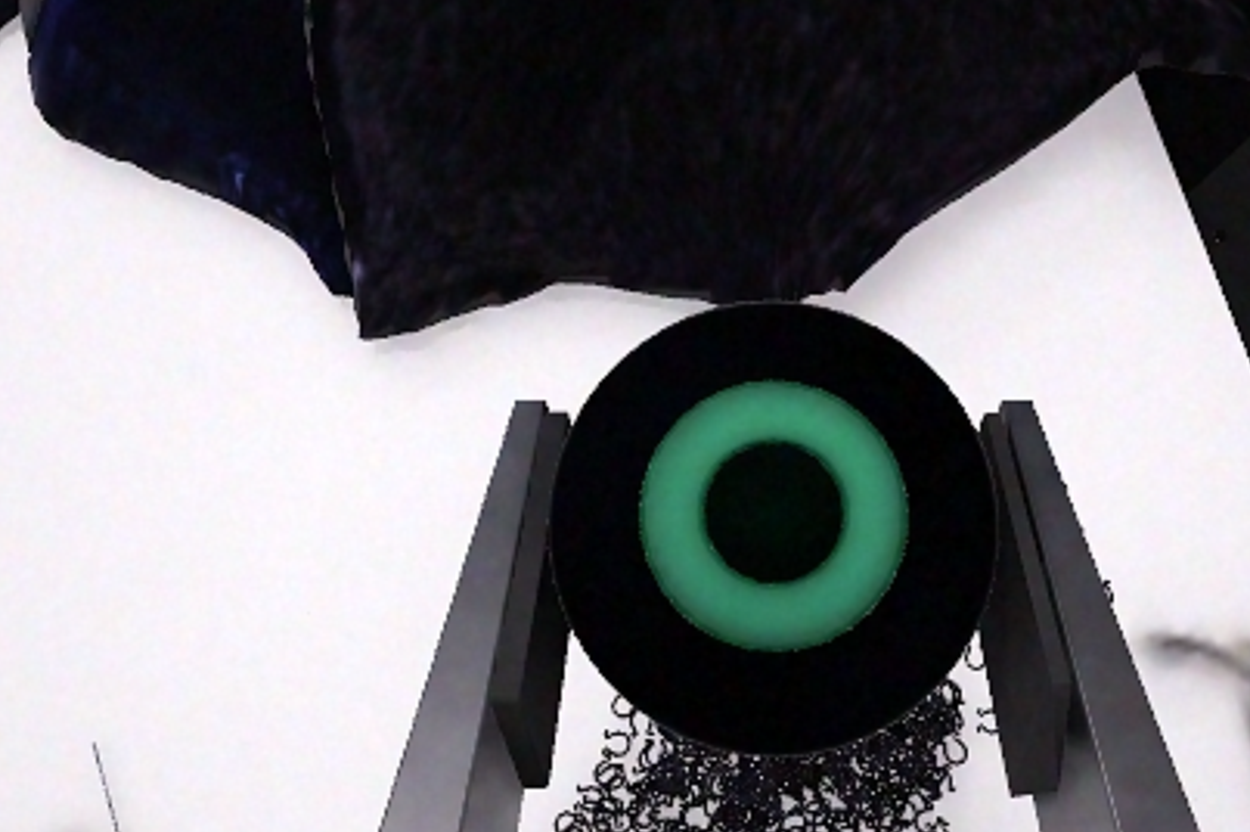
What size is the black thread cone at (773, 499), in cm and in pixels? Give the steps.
Physical size ~ 5.1 cm
Opposite edges: (773, 301), (773, 756)
Apparent size = 756 - 301 = 455 px
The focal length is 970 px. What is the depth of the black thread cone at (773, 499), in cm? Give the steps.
Depth = focal length * physical size / apparent size = 970 * 5.1 / 455 = 10.9 cm
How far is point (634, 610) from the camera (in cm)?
10.8
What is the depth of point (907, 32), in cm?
28.8
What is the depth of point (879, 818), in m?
0.28
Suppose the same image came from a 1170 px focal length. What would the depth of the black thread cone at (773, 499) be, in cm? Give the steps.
Depth = focal length * physical size / apparent size = 1170 * 5.1 / 455 = 13.1 cm
